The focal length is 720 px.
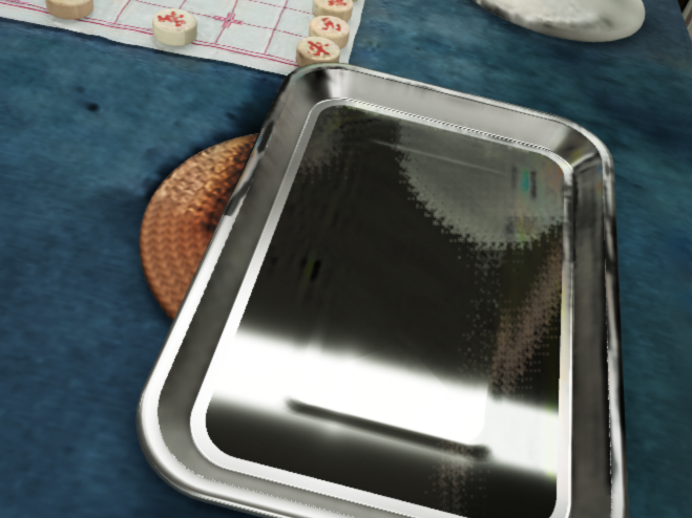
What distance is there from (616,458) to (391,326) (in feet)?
0.32

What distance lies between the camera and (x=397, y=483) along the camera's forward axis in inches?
9.65

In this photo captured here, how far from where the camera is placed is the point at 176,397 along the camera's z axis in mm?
249

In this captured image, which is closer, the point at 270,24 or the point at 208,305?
the point at 208,305

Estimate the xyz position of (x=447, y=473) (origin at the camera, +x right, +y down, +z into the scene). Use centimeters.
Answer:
(3.5, 7.5, 25.0)

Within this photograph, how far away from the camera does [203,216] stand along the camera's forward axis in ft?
1.04

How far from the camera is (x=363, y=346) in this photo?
28.1cm

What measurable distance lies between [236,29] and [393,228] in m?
0.18

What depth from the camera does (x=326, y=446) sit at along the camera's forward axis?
25.1cm

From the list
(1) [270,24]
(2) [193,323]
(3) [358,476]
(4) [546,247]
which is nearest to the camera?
(3) [358,476]

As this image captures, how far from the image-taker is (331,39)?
42.0cm

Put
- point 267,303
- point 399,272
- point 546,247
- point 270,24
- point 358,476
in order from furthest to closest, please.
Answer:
point 270,24 → point 546,247 → point 399,272 → point 267,303 → point 358,476

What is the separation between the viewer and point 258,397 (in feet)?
0.85

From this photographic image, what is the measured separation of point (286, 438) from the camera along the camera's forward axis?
0.823 ft

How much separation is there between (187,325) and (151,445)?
47 mm

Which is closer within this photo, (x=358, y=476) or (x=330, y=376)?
(x=358, y=476)

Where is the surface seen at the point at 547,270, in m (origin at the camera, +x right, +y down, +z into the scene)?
(0.091, 0.005, 0.323)

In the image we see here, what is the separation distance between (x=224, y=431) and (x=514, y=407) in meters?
0.11

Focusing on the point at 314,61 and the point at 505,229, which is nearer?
the point at 505,229

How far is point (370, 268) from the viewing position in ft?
1.01

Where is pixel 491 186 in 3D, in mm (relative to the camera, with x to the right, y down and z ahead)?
(73, -36, 357)

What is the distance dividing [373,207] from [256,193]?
0.06m

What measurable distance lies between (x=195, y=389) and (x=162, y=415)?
2.0 cm
